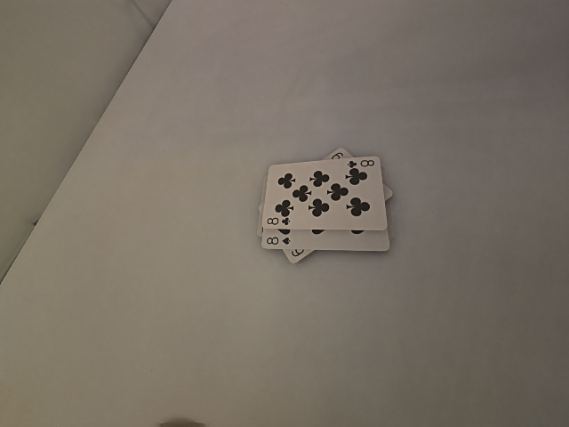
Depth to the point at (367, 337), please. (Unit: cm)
9.9 cm
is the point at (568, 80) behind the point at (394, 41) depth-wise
no
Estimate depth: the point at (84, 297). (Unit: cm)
16.9 cm
